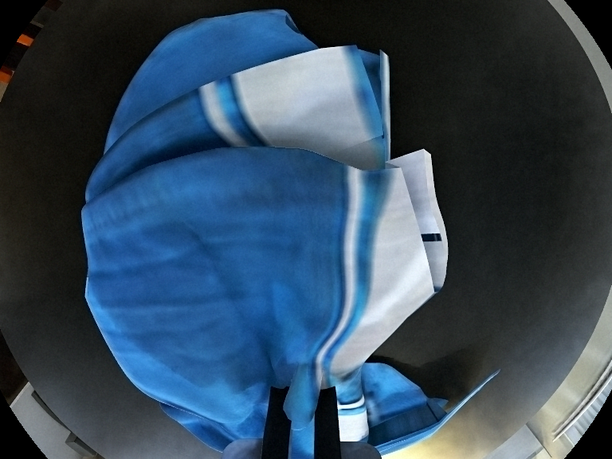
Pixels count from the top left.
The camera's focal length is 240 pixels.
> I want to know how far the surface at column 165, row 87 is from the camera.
Somewhere near 61 mm.
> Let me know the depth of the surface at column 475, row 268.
Maybe 102 mm.
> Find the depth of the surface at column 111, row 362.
Depth: 105 mm.
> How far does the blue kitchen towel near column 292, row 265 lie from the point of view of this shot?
Its depth is about 62 mm.
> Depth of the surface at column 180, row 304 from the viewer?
It's about 61 mm away.
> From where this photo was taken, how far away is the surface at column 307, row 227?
Approximately 56 mm.
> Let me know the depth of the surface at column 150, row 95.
63 mm from the camera.
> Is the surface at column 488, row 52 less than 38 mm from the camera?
no
